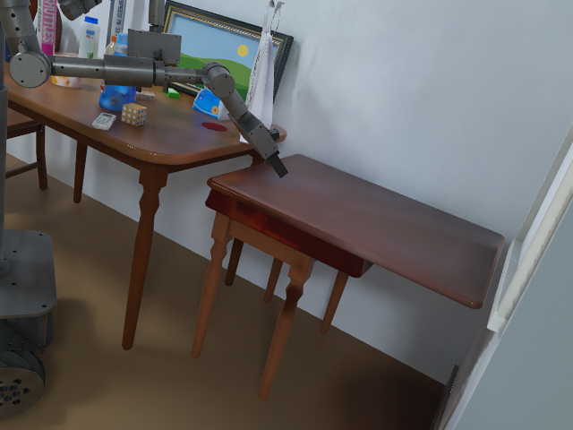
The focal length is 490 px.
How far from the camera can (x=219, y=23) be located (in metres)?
2.042

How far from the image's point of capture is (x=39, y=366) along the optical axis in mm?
1369

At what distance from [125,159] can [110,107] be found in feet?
0.758

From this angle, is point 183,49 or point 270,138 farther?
point 183,49

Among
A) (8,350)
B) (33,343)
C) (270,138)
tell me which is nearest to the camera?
(270,138)

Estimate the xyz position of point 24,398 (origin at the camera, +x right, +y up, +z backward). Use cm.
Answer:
(-72.5, -50.7, -135.8)

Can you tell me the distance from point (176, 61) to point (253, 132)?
20.41 inches

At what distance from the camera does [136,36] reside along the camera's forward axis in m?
1.383

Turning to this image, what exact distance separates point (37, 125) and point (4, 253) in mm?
1095

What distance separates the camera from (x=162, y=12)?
140.7 centimetres

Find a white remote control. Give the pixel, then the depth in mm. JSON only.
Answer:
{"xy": [107, 121], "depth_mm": 1465}

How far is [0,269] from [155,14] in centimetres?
88.3

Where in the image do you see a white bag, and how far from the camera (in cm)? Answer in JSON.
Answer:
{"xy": [262, 102], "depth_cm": 164.8}

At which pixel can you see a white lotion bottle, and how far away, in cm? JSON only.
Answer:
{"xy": [87, 37], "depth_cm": 209.6}

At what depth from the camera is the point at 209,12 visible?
2.041 metres

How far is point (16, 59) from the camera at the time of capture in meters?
0.829

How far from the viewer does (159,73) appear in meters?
1.003

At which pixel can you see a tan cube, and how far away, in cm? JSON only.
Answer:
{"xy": [131, 116], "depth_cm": 153.8}

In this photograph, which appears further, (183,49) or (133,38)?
(183,49)

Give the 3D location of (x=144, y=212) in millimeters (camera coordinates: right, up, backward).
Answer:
(-435, 7, -1506)

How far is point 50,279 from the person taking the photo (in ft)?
4.950
